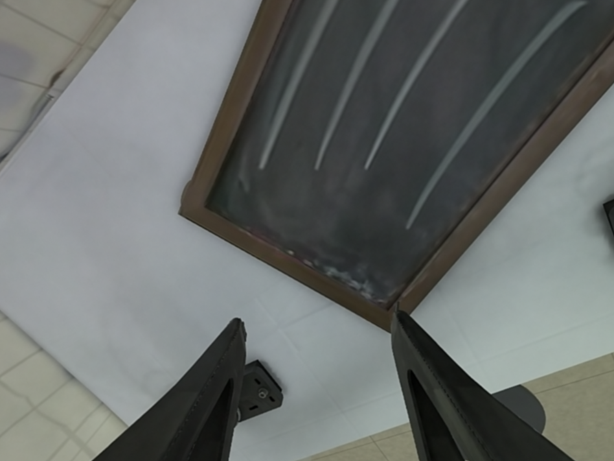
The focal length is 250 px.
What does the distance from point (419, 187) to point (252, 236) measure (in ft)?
0.610

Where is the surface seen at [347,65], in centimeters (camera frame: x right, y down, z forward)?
(3.7, -15.0, 22.9)

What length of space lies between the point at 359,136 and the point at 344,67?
6.1 centimetres

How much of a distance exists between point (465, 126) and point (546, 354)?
300 mm

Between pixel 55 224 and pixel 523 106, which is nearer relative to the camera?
pixel 523 106

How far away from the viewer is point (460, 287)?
29.3cm

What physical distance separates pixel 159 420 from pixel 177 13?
0.327 metres

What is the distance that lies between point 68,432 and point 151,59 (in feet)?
1.767

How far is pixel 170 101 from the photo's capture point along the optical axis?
0.886 ft

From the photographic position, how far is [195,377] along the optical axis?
0.068m

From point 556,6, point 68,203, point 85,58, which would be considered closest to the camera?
point 556,6

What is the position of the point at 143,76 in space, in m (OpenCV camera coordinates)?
(-0.170, -0.161, 0.266)

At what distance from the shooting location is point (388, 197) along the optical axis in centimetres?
26.0

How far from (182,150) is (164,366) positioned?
329 millimetres

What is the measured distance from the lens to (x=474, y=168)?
9.50 inches

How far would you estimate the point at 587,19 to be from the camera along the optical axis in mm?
197

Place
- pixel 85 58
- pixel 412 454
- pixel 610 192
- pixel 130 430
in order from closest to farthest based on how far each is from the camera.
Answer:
1. pixel 130 430
2. pixel 610 192
3. pixel 85 58
4. pixel 412 454

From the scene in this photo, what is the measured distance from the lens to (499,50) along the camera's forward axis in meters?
0.211

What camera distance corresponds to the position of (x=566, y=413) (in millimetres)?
1202

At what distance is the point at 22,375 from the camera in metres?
0.377

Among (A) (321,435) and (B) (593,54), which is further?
(A) (321,435)

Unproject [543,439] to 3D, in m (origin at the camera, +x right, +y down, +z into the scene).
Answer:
(0.045, 0.040, 0.047)

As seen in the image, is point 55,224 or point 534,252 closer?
point 534,252
